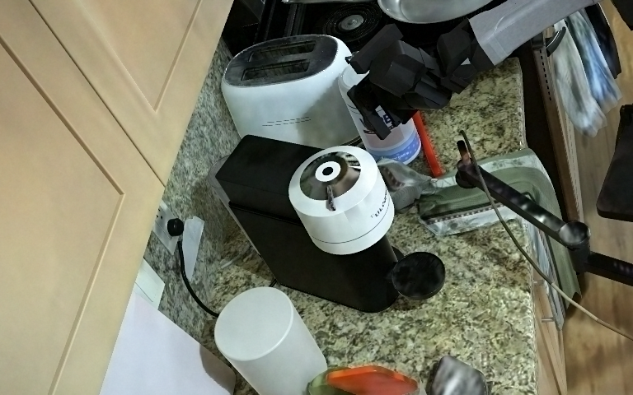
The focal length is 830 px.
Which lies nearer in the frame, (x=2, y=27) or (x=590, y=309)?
(x=2, y=27)

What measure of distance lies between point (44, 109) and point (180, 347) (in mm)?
694

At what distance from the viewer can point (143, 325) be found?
1289mm

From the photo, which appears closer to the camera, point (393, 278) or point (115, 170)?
point (115, 170)

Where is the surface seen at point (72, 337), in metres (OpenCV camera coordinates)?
(-0.211, 0.122, 0.714)

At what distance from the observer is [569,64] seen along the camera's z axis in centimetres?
179.4

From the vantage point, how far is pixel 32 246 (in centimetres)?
68.9

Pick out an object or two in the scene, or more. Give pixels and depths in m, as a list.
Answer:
- stove coil (347, 24): 1.883 m
- black appliance (318, 226): 1.220 m
- white cylinder (275, 360): 1.239 m

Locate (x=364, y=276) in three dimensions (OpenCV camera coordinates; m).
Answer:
(0.078, 0.128, 1.343)

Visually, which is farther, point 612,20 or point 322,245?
point 612,20

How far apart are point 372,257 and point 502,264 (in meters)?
0.23

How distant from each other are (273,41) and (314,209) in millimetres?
617

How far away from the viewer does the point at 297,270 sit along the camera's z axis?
143.1 centimetres

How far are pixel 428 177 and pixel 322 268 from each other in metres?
0.27

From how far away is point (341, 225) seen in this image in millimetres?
1208

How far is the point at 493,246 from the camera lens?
4.671 feet

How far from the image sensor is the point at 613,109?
2.67 metres

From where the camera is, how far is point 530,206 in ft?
3.93
